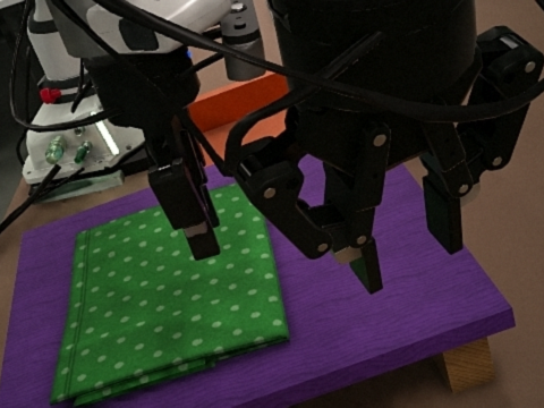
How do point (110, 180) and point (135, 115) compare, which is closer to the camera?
point (135, 115)
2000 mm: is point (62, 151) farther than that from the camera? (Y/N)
N
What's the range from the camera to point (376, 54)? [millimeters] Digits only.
285
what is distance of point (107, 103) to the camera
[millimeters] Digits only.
611
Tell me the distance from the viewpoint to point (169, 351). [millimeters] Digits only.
743
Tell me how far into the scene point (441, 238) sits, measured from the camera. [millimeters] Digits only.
416
